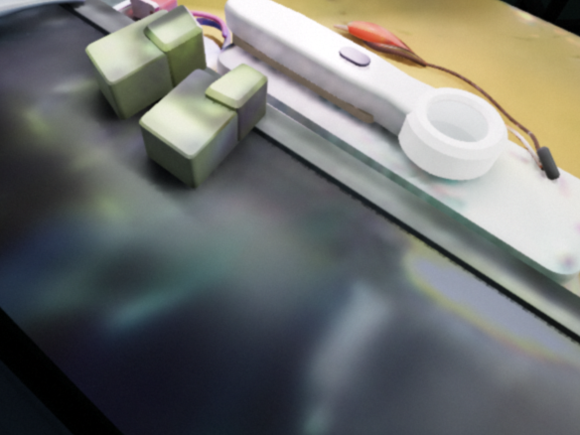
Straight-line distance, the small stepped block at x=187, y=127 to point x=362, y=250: 0.055 m.
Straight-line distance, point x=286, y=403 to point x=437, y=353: 0.036 m.
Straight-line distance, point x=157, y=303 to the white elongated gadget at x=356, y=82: 0.144 m.
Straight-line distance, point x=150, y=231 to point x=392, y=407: 0.069 m.
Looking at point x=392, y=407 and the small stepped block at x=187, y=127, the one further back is the small stepped block at x=187, y=127.
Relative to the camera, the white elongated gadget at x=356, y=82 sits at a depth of 0.211 m.
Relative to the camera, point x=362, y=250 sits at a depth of 0.121 m.
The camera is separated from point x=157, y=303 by 0.106 m.
